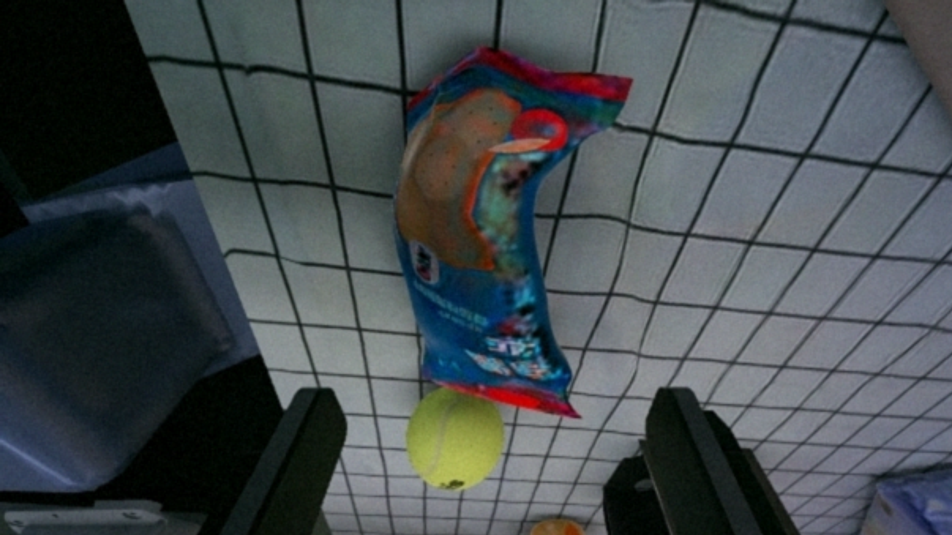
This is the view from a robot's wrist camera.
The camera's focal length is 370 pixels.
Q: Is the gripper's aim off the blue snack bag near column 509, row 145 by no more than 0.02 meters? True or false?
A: false
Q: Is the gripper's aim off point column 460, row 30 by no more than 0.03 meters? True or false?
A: false
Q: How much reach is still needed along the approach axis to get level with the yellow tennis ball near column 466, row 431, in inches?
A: It's 2.4 inches.
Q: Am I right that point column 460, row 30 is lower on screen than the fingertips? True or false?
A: False.
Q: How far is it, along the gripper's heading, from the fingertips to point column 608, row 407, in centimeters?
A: Point column 608, row 407: 10.9 centimeters.
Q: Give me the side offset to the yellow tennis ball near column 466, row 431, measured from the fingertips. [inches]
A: Roughly 0.8 inches left.
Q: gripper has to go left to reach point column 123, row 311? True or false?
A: true
